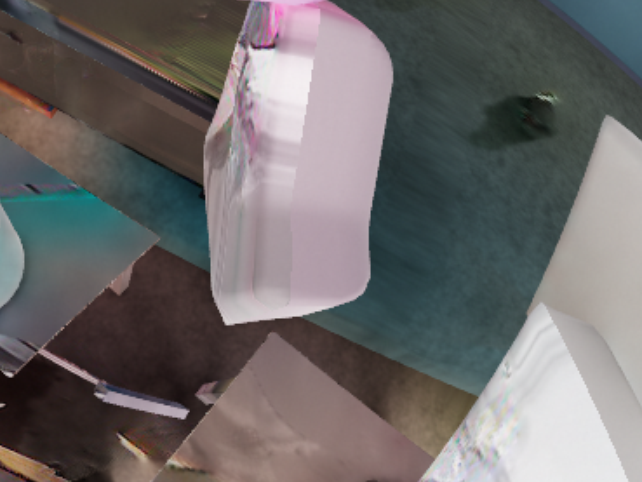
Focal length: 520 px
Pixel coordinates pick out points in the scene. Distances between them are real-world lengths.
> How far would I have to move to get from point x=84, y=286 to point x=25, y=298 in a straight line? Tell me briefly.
That's roughly 93 mm.
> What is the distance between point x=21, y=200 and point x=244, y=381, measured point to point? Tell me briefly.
approx 485 mm
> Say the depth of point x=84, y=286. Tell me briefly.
Maybe 721 mm.
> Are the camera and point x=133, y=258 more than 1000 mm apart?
Nope.
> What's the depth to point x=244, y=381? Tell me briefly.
Roughly 505 mm.
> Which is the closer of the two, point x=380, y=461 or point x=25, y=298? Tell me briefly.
Point x=380, y=461.
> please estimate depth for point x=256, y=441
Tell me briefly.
Estimated at 490 mm.
